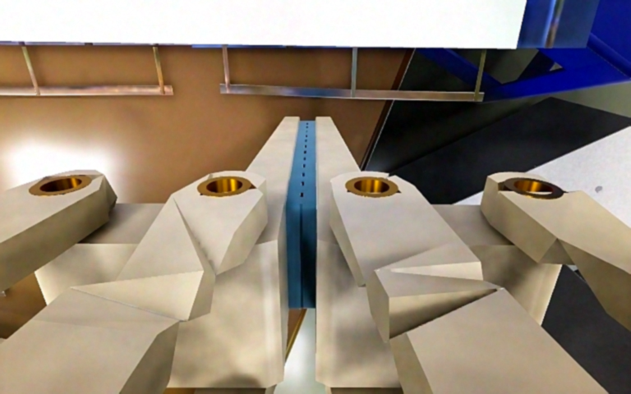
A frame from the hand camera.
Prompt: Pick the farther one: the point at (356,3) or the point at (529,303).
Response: The point at (356,3)

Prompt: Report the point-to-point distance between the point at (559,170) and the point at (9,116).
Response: 70.4 cm

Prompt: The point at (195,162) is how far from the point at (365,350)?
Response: 8.9 cm

